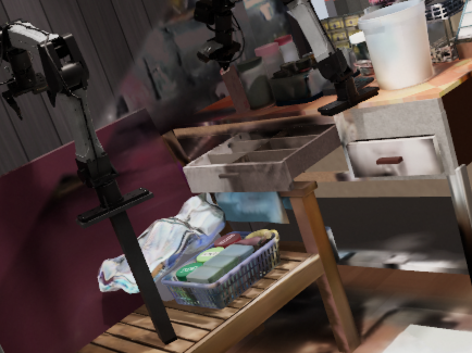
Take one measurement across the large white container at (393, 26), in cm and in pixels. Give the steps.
Real size ≈ 18.1 cm
Opposite edges: (369, 56), (428, 36)
Size in pixels = √((428 − 369)² + (56 − 36)²) = 62 px
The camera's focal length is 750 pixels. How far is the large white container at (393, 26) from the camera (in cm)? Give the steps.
Distance from the camera = focal length × real size / size in pixels = 750 × 18.1 / 62 = 219.0 cm
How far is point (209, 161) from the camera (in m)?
2.612
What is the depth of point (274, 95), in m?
2.624
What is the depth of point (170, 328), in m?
2.153
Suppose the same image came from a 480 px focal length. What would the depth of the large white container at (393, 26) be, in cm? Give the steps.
Distance from the camera = focal length × real size / size in pixels = 480 × 18.1 / 62 = 140.1 cm
